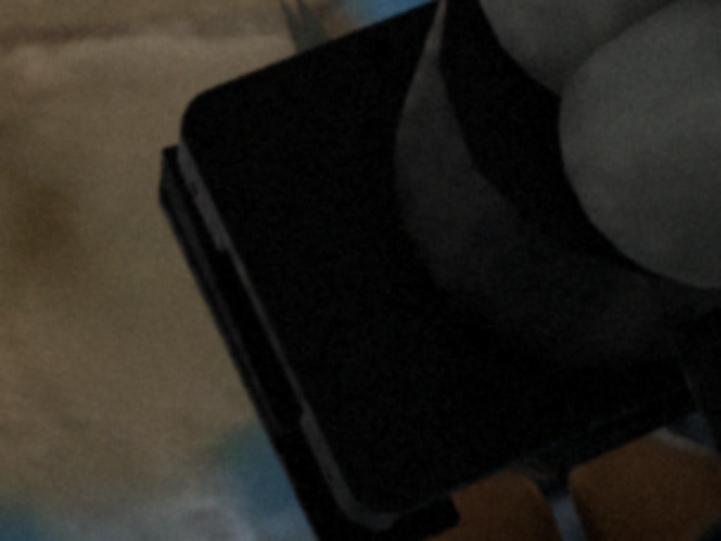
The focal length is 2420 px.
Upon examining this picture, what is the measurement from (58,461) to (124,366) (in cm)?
2.2

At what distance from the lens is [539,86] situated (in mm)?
297

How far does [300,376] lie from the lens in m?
0.330

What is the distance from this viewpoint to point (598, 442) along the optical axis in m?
0.342

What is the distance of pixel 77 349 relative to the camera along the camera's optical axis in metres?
0.454

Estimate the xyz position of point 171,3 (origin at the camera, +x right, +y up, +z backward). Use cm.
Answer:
(-3.8, 5.4, -49.3)

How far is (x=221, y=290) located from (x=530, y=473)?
102mm

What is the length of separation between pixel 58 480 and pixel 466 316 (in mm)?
131

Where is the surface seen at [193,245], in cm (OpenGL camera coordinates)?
(-2.5, 0.4, -35.9)

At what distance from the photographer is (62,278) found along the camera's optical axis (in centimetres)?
46.2

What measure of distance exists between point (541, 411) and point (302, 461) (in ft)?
0.138

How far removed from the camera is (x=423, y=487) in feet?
1.073

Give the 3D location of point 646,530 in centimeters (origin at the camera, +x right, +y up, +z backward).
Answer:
(5.0, -4.6, -42.3)

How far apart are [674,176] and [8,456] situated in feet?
0.665

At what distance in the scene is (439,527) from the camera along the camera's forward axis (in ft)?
1.165

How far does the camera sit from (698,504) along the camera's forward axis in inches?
16.76

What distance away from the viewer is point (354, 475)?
1.071 ft
